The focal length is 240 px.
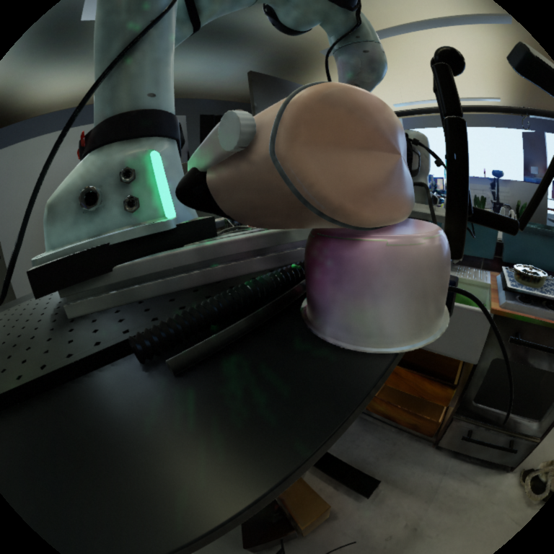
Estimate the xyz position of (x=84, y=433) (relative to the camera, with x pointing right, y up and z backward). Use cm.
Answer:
(-9.9, -8.1, -7.8)

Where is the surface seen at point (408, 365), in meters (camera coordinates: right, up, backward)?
(0.462, -0.310, -0.724)

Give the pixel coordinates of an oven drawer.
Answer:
(473, 445)

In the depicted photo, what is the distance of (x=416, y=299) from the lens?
0.117 metres

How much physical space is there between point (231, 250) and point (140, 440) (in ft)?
0.598

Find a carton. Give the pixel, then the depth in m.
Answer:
(311, 504), 0.409 m

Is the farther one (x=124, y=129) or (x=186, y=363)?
(x=124, y=129)

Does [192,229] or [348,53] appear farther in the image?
[348,53]

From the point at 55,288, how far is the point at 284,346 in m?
0.205

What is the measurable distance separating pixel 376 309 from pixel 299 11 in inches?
20.79

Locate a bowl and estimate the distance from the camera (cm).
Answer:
(356, 269), 12.2 cm

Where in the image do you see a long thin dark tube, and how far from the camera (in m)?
[213, 345], 0.142 m

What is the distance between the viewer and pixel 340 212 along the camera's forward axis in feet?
0.359

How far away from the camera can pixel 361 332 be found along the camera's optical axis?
0.132m

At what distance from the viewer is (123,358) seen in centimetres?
14.3

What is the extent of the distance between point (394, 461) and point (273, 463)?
33.05 inches

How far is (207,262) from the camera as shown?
238 mm

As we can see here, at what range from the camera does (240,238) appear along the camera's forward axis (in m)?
0.233

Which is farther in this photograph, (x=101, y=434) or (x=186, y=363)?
(x=186, y=363)

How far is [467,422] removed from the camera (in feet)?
1.534

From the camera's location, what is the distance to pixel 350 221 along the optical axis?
115mm
